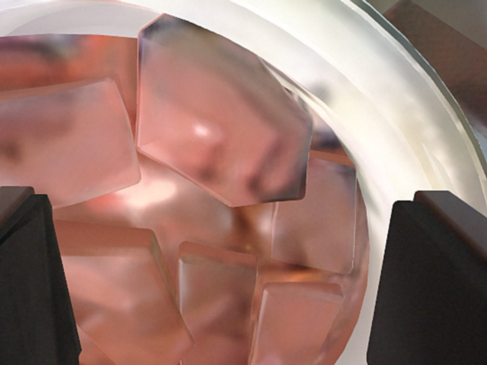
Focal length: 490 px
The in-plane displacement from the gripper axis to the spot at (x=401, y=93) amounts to 3 cm to the right and 2 cm up.
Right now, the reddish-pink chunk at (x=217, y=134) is 4 cm from the gripper tips.
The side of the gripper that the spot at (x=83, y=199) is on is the left.
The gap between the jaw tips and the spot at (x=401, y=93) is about 5 cm.
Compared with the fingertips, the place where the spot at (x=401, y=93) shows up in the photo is higher.
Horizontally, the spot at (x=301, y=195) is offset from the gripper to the right.
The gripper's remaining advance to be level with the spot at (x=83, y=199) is 5 cm.
